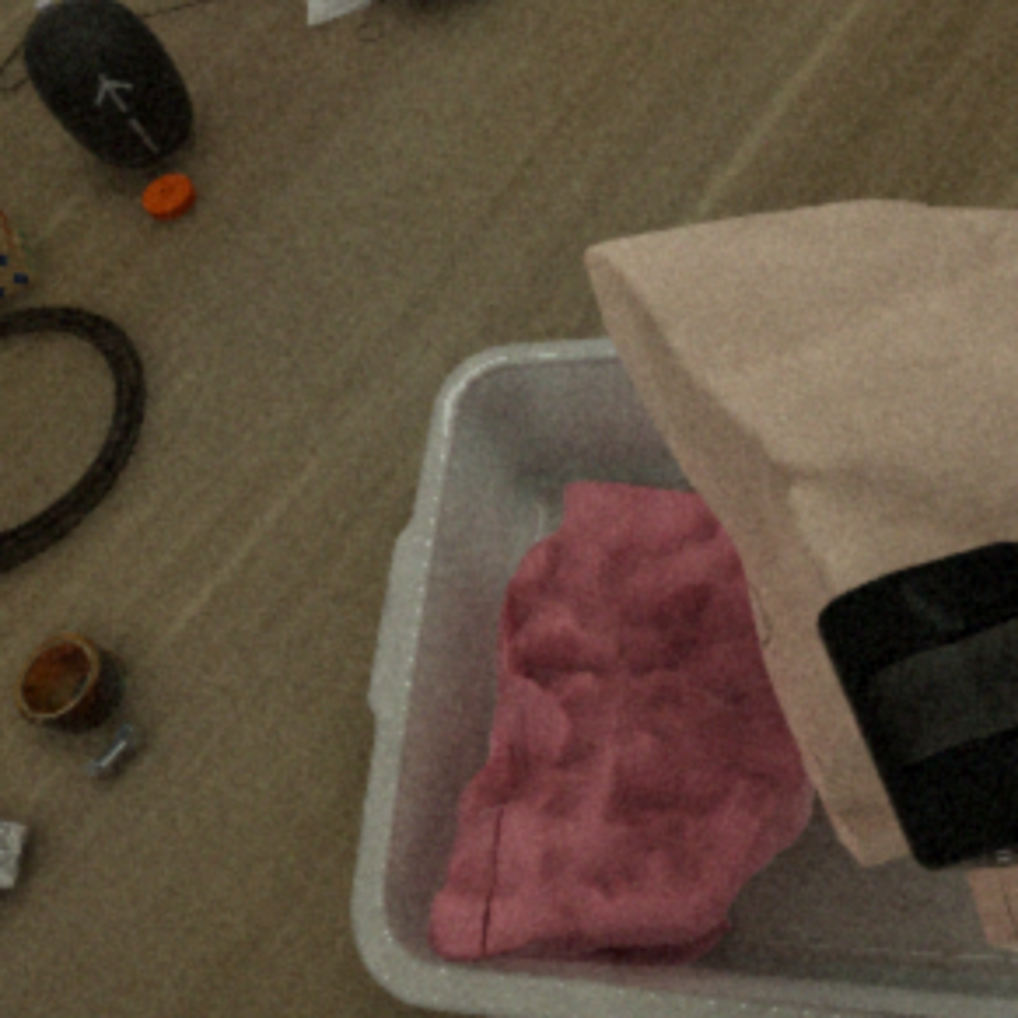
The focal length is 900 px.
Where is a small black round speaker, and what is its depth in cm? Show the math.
Position in the image: (127, 64)
Endpoints: (70, 132), (145, 24)
Size in the image = √((145 - 70)² + (132 - 24)²) = 131 px
Physical size ≈ 9.3 cm
Distance = focal length × physical size / size in the image = 900 × 9.3 / 131 = 63.9 cm
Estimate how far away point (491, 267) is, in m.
0.576
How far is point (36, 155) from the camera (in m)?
0.736
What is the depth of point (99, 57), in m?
0.614
